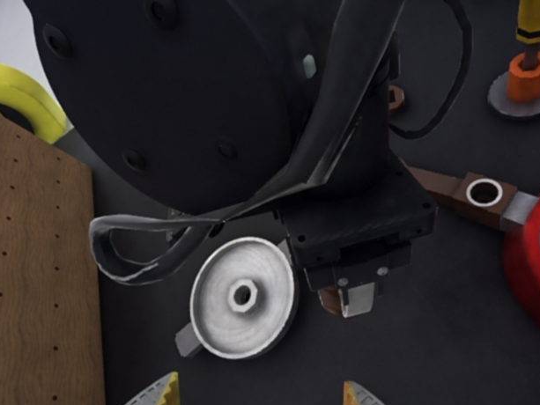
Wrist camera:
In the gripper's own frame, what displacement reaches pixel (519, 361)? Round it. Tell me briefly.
Shift 0.18 m right, 0.06 m down and 0.12 m forward.
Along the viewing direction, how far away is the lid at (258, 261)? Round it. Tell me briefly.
Its depth is about 0.36 m.
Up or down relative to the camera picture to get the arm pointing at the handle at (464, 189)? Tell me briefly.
Up, as the camera sees it.
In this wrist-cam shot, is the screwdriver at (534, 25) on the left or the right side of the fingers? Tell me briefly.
My answer: right.
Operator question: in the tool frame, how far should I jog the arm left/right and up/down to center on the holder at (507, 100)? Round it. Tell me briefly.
Shift 0.21 m right and 0.13 m up.
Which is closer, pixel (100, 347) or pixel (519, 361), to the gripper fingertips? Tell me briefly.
That's pixel (519, 361).
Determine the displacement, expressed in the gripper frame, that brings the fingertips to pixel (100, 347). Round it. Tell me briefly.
Move 0.21 m left, 0.15 m down and 0.28 m forward.
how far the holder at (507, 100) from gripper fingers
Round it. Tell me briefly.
It's 0.33 m.
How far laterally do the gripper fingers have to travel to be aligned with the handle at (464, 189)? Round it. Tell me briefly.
0.15 m right to line up with the handle at (464, 189).
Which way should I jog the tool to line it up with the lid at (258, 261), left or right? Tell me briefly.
Hmm, left.
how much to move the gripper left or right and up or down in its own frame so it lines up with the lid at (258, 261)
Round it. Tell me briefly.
Go 0.01 m left and 0.03 m down.
